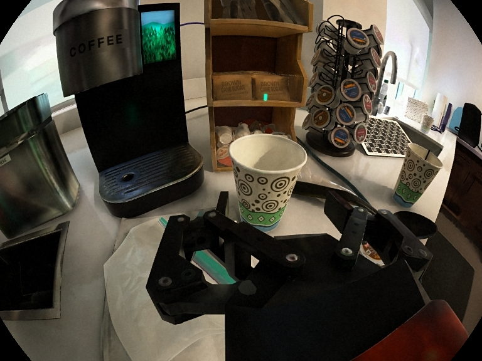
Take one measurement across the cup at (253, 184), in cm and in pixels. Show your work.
True span ≈ 11.7 cm
Edge pixels: (240, 215), (276, 134)
Span in pixels = √((276 − 240)² + (215 − 134)²) = 89 px
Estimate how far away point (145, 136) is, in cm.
32.5
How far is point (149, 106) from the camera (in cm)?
30.0
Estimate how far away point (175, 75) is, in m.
0.298
